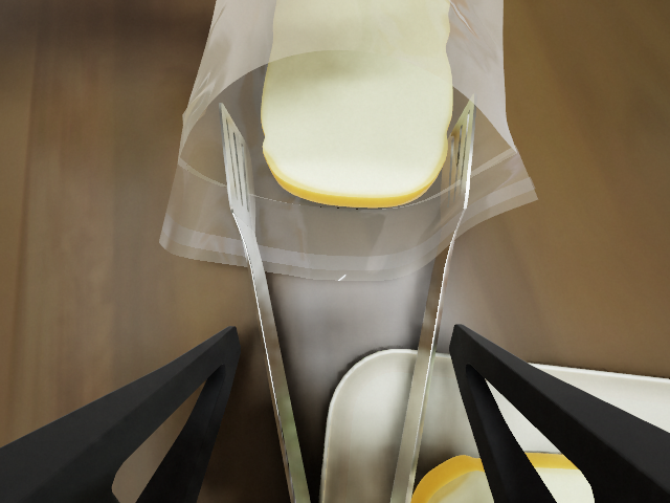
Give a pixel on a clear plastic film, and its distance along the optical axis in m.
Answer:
[366,265], 0.140 m

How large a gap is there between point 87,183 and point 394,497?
23.1 cm

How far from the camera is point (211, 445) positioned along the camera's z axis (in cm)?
9.4

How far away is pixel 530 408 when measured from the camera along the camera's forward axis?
0.217 feet

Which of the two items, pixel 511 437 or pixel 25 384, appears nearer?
pixel 511 437

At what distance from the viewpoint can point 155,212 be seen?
0.161 metres

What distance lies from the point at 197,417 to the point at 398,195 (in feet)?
0.410

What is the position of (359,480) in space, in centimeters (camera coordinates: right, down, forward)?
(1.1, 10.2, 12.2)

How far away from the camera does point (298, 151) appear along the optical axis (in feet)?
0.484

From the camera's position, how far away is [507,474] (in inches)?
3.11

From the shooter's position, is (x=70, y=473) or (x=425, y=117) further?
(x=425, y=117)

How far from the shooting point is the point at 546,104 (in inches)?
6.58

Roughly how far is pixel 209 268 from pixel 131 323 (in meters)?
0.049

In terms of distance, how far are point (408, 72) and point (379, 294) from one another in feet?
0.416

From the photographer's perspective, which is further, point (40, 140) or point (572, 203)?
point (40, 140)

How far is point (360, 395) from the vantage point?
13.1cm

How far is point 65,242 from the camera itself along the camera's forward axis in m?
0.158

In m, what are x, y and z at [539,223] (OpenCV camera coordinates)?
(0.112, -0.015, 0.150)
